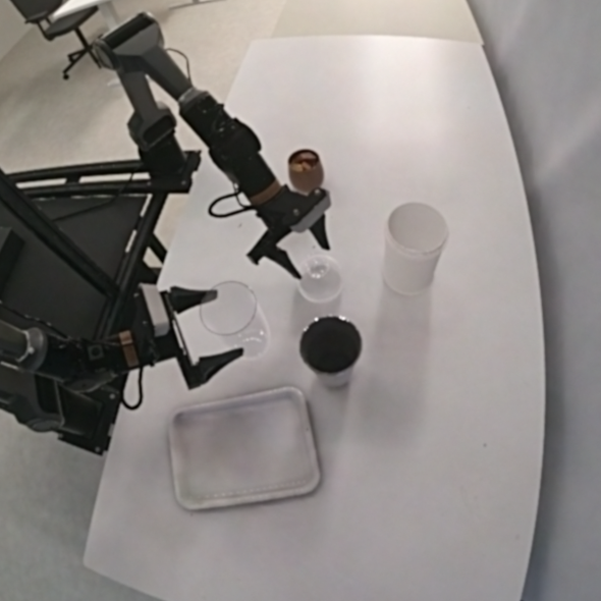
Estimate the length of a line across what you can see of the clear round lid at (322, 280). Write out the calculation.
Physical size ≈ 8.5 cm
Opposite edges: (302, 261), (337, 295)
Apparent size = √((337 - 302)² + (295 - 261)²) = 49 px
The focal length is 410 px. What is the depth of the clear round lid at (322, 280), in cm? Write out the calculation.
Depth = focal length × physical size / apparent size = 410 × 8.5 / 49 = 71.1 cm
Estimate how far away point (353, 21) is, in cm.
112.0
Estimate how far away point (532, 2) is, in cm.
60.5
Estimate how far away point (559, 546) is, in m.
0.425
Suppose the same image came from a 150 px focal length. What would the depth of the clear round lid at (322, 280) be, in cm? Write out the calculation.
Depth = focal length × physical size / apparent size = 150 × 8.5 / 49 = 26.0 cm
